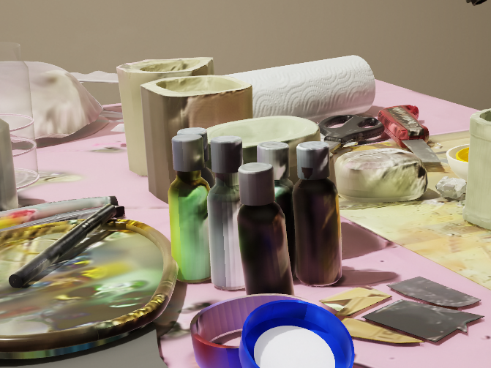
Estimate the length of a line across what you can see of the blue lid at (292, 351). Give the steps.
Physical span ≈ 5.7 cm
Endpoints: (240, 338), (352, 366)
Span in pixels = √((352 − 240)² + (366 − 338)²) = 115 px
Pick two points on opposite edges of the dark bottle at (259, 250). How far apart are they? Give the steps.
Physical span ≈ 2.9 cm
Endpoints: (240, 253), (287, 247)
Span in pixels = √((287 − 240)² + (253 − 247)²) = 47 px
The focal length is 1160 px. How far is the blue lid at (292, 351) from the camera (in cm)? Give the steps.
Depth = focal length × physical span / span in pixels = 1160 × 5.7 / 115 = 57.5 cm
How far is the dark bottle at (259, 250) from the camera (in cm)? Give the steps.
Depth = focal length × physical span / span in pixels = 1160 × 2.9 / 47 = 71.6 cm
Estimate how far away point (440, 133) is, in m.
1.15
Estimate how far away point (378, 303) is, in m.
0.71
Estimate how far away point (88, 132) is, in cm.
122.4
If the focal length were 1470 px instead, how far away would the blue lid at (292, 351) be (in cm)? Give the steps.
Depth = focal length × physical span / span in pixels = 1470 × 5.7 / 115 = 72.9 cm
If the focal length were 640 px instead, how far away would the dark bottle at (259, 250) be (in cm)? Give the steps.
Depth = focal length × physical span / span in pixels = 640 × 2.9 / 47 = 39.5 cm
